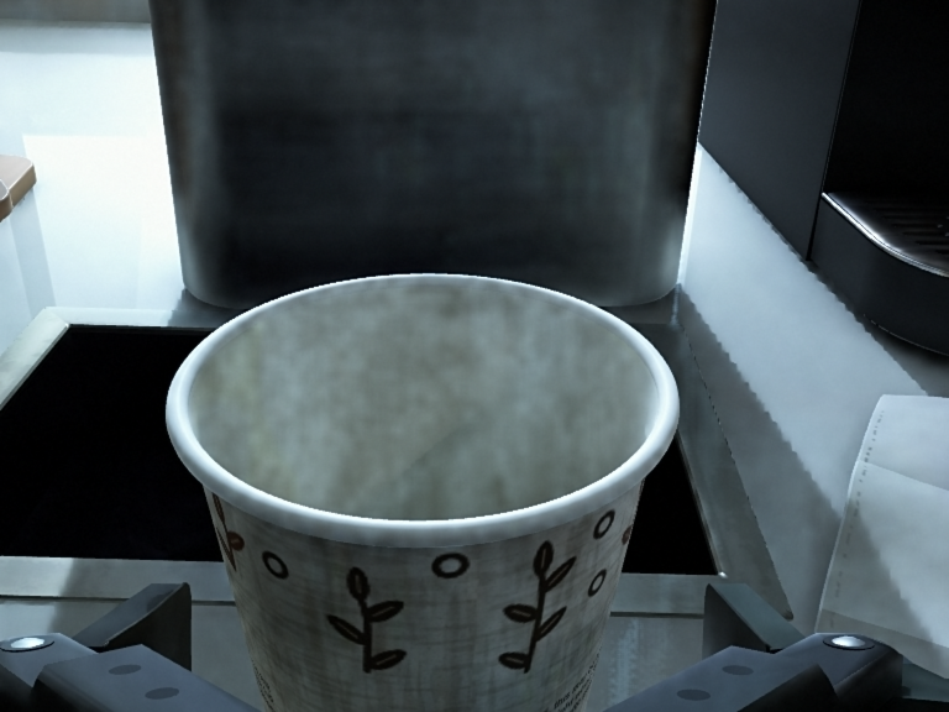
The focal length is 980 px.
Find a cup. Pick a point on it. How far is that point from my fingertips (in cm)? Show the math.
Where the fingertips would meet: pixel (451, 618), depth ≈ 17.8 cm
Cup: pixel (386, 449), depth ≈ 22.3 cm
Forward = object depth - fingertip depth = 22.3 - 17.8 = 4.5 cm
Right of the fingertips ≈ -1.6 cm
Down from the fingertips ≈ -2.6 cm
Total distance = √(forward² + right² + down²) = √(4.5² + (-1.6)² + (-2.6)²) = 5.4 cm
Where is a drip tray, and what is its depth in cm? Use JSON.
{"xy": [868, 279], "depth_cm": 44.3}
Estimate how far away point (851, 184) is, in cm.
49.0
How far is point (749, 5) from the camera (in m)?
0.595
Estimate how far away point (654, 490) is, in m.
0.406
